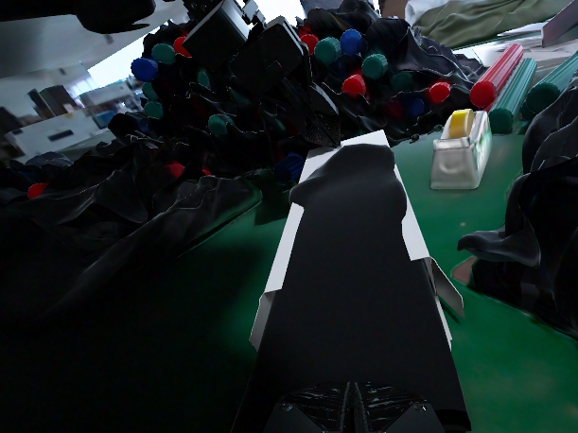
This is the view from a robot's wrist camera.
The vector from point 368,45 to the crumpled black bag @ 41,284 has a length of 56 cm.
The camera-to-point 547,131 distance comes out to 20 cm.
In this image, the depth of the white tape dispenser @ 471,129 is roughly 32 cm.
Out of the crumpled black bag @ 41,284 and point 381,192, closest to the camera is point 381,192.
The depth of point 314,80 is 53 cm.
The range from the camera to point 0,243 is 45 cm.
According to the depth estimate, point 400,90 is 50 cm from the camera.
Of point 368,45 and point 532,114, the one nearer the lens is point 532,114.
